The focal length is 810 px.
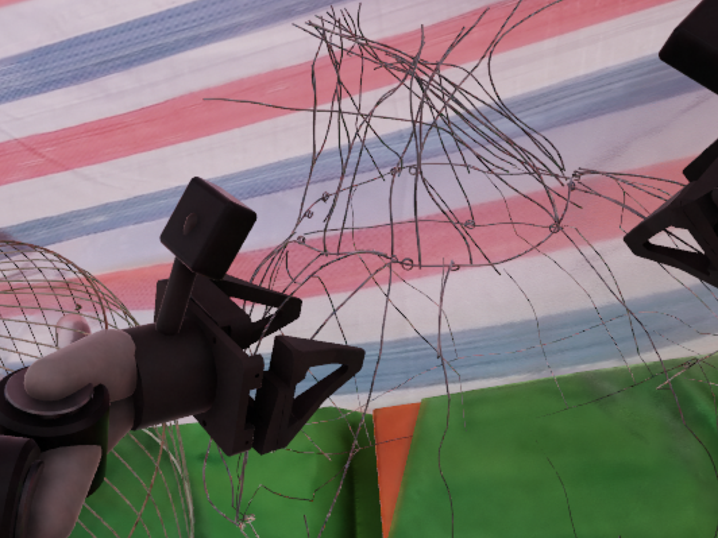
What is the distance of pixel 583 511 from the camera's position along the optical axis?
67.2 centimetres

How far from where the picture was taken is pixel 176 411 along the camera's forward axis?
434 mm

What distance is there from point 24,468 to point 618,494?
501 millimetres

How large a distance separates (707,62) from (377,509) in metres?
0.502

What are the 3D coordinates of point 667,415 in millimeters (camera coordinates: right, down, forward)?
(252, 124, 723)

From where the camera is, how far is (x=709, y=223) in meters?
0.454

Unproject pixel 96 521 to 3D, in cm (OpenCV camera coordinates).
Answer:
(-28.6, 27.7, 84.9)

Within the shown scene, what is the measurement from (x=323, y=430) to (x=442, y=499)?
196 millimetres

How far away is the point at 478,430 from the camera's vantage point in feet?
2.484

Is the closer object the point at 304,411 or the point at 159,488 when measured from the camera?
the point at 304,411

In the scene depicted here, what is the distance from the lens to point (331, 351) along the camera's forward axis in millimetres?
469

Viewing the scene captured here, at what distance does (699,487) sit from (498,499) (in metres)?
0.148

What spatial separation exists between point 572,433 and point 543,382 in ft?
0.212

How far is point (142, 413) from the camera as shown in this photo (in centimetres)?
41.8

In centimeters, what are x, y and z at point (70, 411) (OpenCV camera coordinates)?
(-13.3, 6.7, 35.9)

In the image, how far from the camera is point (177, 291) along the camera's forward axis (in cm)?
42.5

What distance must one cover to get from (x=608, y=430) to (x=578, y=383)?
0.192ft

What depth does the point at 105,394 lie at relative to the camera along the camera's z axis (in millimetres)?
382

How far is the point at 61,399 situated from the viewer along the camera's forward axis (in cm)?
36.3
